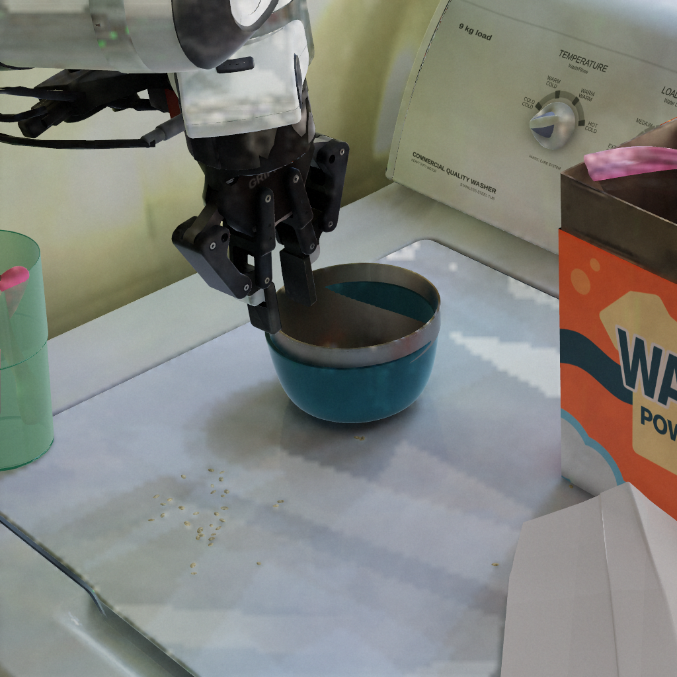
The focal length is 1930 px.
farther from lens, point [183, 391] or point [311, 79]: Point [311, 79].
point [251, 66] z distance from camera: 3.5 ft.
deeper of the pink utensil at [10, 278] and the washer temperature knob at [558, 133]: The washer temperature knob.
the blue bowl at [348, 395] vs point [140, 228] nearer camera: The blue bowl at [348, 395].
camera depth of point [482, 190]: 4.9 ft.
